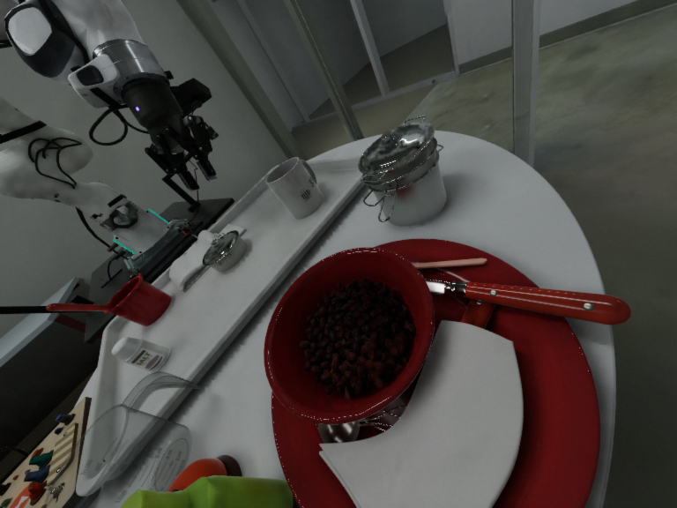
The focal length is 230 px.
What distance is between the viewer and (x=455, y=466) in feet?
0.42

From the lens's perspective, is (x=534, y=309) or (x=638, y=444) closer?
(x=534, y=309)

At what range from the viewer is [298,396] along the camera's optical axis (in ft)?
0.61

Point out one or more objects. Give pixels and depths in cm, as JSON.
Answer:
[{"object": "white mug", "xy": [303, 190], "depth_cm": 45.0}, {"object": "red handled knife", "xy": [585, 302], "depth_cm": 14.3}, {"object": "small white shaker", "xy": [158, 354], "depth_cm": 38.6}, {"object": "white napkin", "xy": [473, 371], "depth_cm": 15.3}]

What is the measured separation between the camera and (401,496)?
0.13 meters

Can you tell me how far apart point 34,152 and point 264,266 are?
75.7cm

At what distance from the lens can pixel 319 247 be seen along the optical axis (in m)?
0.40

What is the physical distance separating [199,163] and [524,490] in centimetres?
55.7

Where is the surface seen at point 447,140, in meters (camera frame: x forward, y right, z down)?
(0.421, 0.198, -0.206)

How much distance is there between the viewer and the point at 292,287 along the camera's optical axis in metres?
0.26

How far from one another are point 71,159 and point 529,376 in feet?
3.66

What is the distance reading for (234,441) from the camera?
0.25 meters

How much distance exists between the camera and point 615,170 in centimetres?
99.9

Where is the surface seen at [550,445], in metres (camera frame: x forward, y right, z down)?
(0.130, 0.119, 0.108)

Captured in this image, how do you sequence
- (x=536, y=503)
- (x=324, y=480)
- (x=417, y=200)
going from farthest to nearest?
1. (x=417, y=200)
2. (x=324, y=480)
3. (x=536, y=503)

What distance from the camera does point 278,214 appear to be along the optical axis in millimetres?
562

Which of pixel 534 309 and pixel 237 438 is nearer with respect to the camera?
pixel 534 309

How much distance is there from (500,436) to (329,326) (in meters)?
0.15
